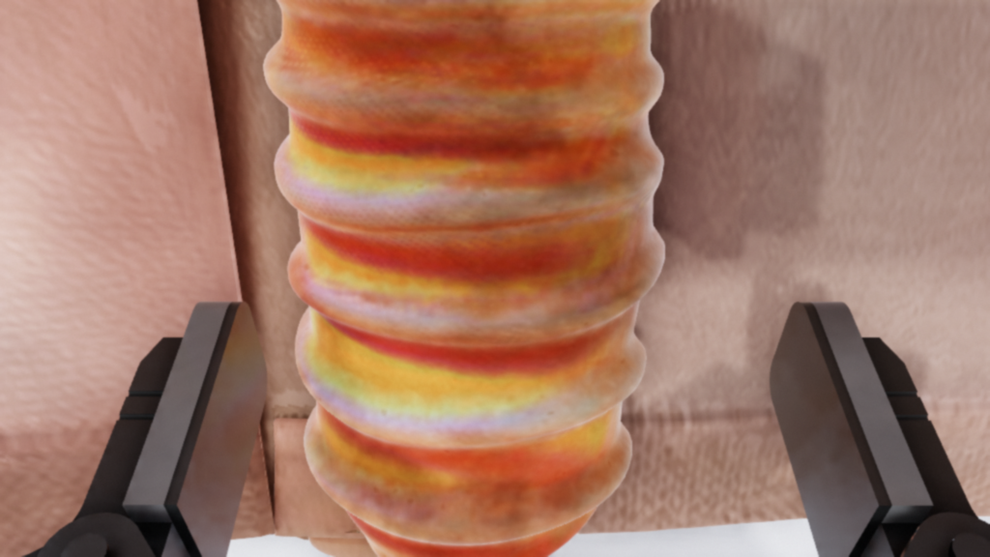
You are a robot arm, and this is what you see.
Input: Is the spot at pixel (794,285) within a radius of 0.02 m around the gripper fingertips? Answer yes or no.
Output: no
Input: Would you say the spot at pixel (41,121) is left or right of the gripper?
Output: Left, as far as I can tell.
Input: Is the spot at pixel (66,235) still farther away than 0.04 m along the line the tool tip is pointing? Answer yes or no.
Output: no
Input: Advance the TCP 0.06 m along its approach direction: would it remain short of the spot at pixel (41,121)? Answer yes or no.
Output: no
